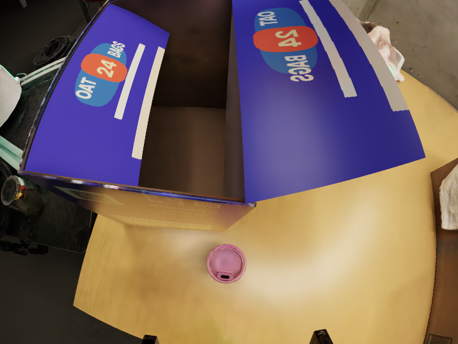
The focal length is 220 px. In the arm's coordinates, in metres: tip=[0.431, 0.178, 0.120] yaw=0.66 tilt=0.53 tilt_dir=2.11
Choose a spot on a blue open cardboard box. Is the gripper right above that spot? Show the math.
Blue open cardboard box: at (170, 84)
Going straight down, the gripper lands at: (219, 284)
Error right in the image ≈ -0.087 m
Error up in the image ≈ 0.312 m
Image right, in the arm's axes = (cos(yaw), sin(yaw)) = (cos(0.66), sin(0.66)) = (0.790, 0.613)
Image up, in the arm's axes = (-sin(yaw), cos(yaw)) = (-0.613, 0.790)
Move = error right · image right + error up · image up = -0.087 · (0.790, 0.613) + 0.312 · (-0.613, 0.790) = (-0.260, 0.193) m
Goal = tip + move = (0.431, 0.178) + (-0.260, 0.193) = (0.171, 0.371) m
Distance to move = √((-0.260)² + 0.193²) = 0.324 m
Lined up (within 0.02 m)? 0.324 ≥ 0.02, so no
